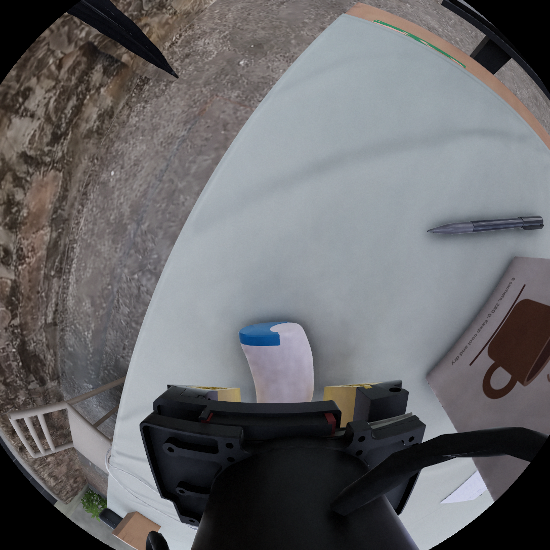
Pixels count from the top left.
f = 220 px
Operator: I'd like to know the vertical offset, gripper frame, from my fingers' line to point (166, 315). (Unit: meters) Just the number. Positive means up.
Robot: 0.057
Operator: Align with point (172, 361): left or right?
Robot: left
Operator: How far does point (213, 367) sit from the gripper fingertips, in meters? Just the number.
Robot: 0.063
Operator: Gripper-frame vertical error to point (172, 361), in meters? Just the number. Positive means up.
Robot: 0.013
Operator: How far does point (166, 315) lie from the point of view of this shot, in meters? Just the number.
Robot: 0.173
Operator: Quick one: depth of point (172, 361), in meters? Just the number.
Robot: 0.177
